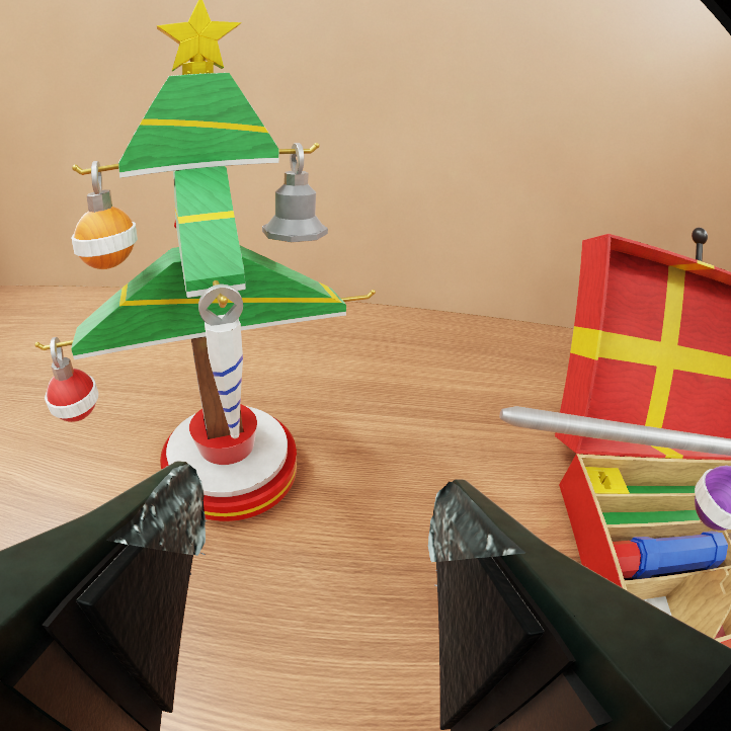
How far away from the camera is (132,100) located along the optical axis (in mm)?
439

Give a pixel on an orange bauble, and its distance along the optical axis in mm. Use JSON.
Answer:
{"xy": [104, 238], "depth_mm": 182}

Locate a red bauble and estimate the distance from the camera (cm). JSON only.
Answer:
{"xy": [63, 389], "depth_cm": 21.9}

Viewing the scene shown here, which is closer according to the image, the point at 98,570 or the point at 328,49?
the point at 98,570

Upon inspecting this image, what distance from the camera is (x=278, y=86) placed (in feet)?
1.459

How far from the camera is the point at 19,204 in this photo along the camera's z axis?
507mm

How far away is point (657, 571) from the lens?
0.246 m

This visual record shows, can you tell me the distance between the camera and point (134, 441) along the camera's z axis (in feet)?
1.121

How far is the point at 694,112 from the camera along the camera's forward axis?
421 millimetres

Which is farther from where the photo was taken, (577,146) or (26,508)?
(577,146)

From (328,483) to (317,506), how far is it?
0.083ft

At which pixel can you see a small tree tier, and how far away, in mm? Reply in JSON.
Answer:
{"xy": [176, 127], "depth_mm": 173}

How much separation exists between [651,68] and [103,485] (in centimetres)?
80.6

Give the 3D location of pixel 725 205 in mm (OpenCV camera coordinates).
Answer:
(588, -260, 488)

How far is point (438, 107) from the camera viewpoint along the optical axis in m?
0.459

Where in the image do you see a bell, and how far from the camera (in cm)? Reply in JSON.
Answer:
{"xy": [285, 228], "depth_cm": 23.1}

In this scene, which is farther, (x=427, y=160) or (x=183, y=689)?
(x=427, y=160)

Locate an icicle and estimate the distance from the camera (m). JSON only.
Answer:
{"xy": [219, 338], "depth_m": 0.171}

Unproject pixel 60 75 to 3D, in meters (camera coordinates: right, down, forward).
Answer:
(-0.430, -0.422, 0.400)

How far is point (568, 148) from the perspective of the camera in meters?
0.476

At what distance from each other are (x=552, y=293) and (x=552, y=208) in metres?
0.129

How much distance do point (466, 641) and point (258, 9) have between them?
600 millimetres
